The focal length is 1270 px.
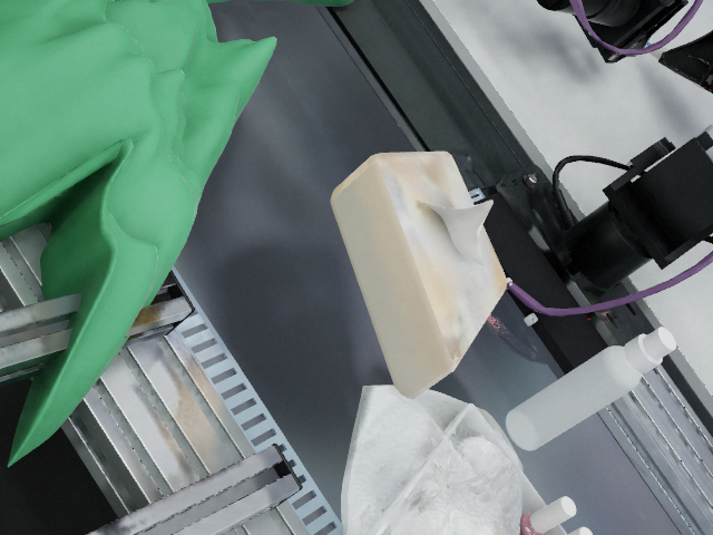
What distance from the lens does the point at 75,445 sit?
71.4 centimetres

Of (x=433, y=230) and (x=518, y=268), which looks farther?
(x=518, y=268)

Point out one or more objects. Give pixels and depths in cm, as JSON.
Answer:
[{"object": "white tray", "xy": [530, 502], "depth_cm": 85.4}, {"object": "spray bottle", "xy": [543, 410], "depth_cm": 90.5}, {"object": "nail polish", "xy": [538, 522], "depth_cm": 82.5}]

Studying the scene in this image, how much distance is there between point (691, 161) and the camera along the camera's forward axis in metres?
1.025

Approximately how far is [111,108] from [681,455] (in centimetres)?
59.6

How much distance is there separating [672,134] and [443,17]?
13.75 inches

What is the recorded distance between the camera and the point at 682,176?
1.029 meters

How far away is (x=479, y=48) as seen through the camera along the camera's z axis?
1.233 m

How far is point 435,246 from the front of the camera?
894mm

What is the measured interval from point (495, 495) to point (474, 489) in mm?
15

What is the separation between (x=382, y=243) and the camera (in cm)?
89.4

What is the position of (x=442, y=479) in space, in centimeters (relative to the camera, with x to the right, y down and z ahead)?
(5.5, 13.6, 81.3)

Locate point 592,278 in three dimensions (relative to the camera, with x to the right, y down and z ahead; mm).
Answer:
(200, 9, 1074)

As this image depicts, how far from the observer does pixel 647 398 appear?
1091 millimetres

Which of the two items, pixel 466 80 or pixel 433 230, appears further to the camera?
pixel 466 80

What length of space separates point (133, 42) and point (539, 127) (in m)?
0.556

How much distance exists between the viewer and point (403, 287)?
874 millimetres

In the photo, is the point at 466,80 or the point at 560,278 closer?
the point at 560,278
